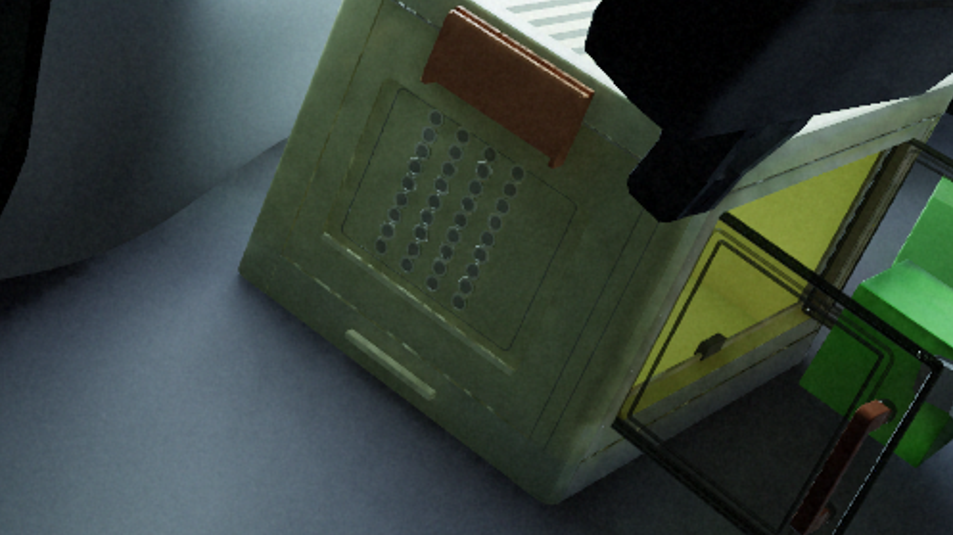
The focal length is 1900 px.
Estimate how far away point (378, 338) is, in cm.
80.8
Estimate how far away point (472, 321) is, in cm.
78.2
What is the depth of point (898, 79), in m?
0.527
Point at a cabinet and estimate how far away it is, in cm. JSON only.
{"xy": [399, 135], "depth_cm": 78.5}
